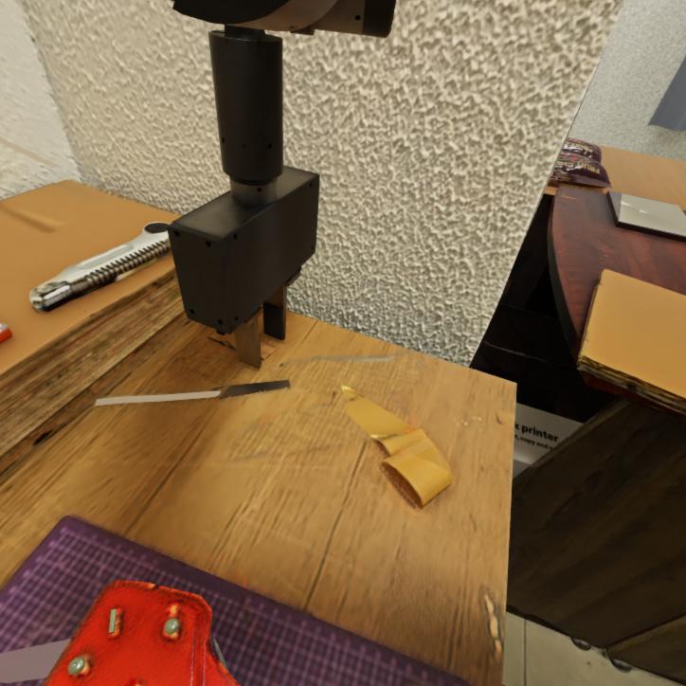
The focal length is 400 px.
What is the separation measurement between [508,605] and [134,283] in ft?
3.435

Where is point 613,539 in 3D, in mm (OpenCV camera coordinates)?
(440, 320, 652)

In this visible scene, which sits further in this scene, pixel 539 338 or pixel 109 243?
pixel 539 338

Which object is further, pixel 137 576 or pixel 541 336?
pixel 541 336

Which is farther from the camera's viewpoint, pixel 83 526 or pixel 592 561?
pixel 592 561

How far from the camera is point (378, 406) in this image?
40.5 centimetres

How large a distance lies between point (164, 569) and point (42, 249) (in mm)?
321

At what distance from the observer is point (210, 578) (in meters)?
0.274

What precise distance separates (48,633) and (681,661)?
1.128 metres

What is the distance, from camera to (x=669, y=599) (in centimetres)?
70.2

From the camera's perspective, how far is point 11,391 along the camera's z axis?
28.8 cm

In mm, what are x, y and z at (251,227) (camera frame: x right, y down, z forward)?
(-68, -86, 300)

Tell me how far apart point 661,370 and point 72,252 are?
0.646 meters

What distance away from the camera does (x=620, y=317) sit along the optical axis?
535mm

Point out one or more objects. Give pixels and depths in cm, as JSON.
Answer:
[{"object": "curled strip", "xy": [421, 463], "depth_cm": 34.5}, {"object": "silver utility knife", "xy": [59, 289], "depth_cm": 32.7}]

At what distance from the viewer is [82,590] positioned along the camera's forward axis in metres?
0.261

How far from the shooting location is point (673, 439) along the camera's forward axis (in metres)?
0.493

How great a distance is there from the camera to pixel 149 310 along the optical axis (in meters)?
0.394
